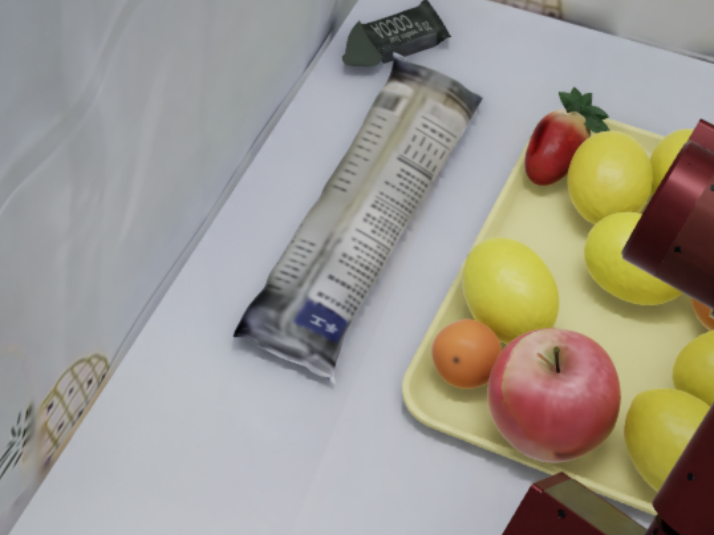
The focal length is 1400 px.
**Question:** Of the black snack bar packet seen at column 424, row 24 and the red apple seen at column 554, row 388, which sits deeper in the scene?
A. the red apple
B. the black snack bar packet
**Answer:** B. the black snack bar packet

**Question:** How much distance lies between the yellow lemon seen at column 620, row 167 and the black snack bar packet seen at column 424, row 24, point to point?
A. 0.11 meters
B. 0.49 meters
C. 0.05 meters
D. 0.23 meters
**Answer:** D. 0.23 meters

**Question:** Please report the distance between the lens and the red strawberry seen at column 552, row 150.
A. 0.46 meters
B. 1.01 meters
C. 0.21 meters
**Answer:** B. 1.01 meters

**Question:** How far does the small orange fruit seen at column 463, row 365 lie from the point of view of this shot?
A. 3.76 meters
B. 0.89 meters
C. 1.83 meters
D. 7.75 meters
**Answer:** B. 0.89 meters

**Question:** Please report the distance between the lens and the yellow lemon seen at column 620, row 167.
A. 0.28 meters
B. 0.52 meters
C. 0.97 meters
D. 1.78 meters
**Answer:** C. 0.97 meters

**Question:** From the camera, how far is the spot at column 563, row 323?
A. 0.25 meters
B. 0.95 meters
C. 0.49 meters
**Answer:** B. 0.95 meters

**Question:** What's the range from the camera to the spot at column 333, row 191?
A. 0.46 meters
B. 0.22 meters
C. 2.14 meters
D. 1.00 meters
**Answer:** D. 1.00 meters

